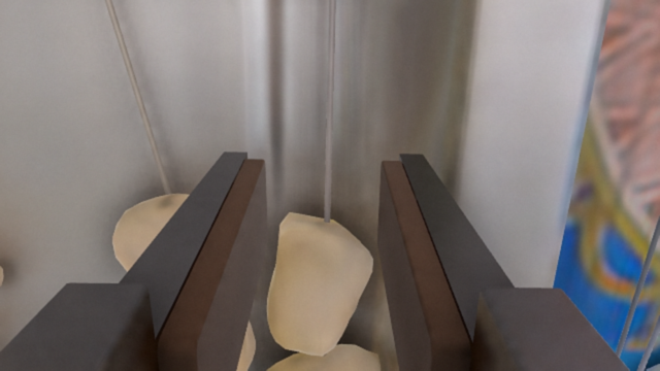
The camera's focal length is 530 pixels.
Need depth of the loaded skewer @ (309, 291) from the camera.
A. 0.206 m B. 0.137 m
B
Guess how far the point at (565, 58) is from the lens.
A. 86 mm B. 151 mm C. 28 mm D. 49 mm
A
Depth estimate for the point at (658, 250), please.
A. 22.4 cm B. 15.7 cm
B
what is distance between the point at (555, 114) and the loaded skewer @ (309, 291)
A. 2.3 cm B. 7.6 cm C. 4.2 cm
B
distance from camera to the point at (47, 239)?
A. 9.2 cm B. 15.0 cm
B
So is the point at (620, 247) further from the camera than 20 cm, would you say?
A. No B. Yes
A
